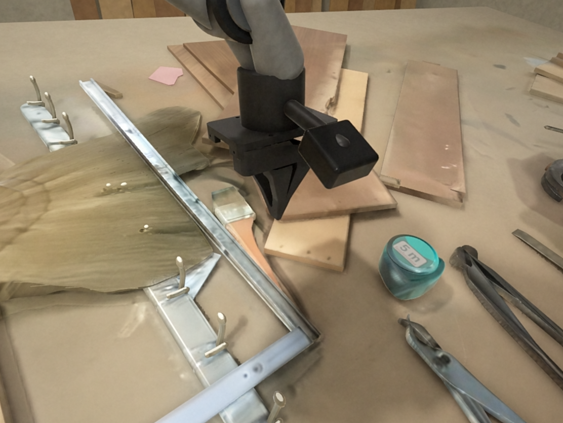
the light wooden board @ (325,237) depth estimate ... 44 centimetres
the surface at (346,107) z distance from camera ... 70 centimetres
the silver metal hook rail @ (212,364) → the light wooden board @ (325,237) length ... 19 centimetres
